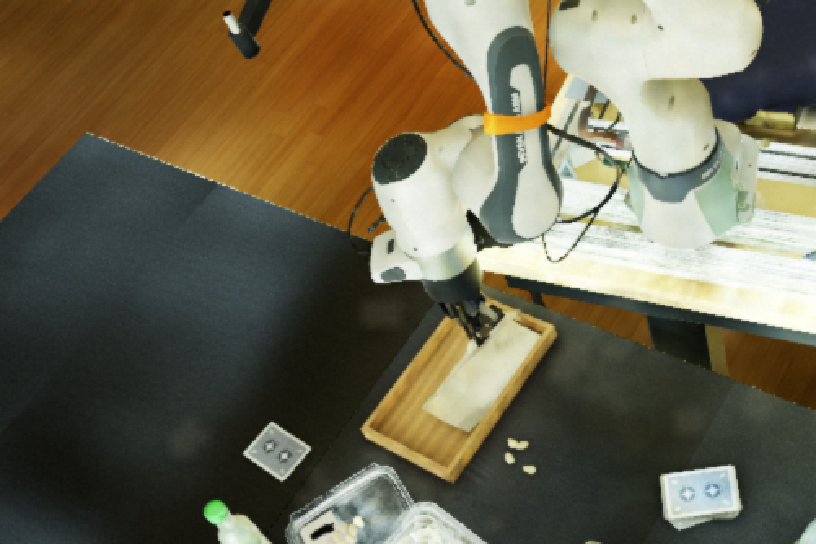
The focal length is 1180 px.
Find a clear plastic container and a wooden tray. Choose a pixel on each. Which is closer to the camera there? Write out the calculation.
Clear plastic container: at (465, 538), depth: about 149.8 cm
Wooden tray: at (530, 355), depth: about 168.0 cm
Depths: 149.8 < 168.0
Closer to the camera: clear plastic container
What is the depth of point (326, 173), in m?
3.106
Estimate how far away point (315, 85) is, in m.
3.326
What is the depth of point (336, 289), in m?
1.870
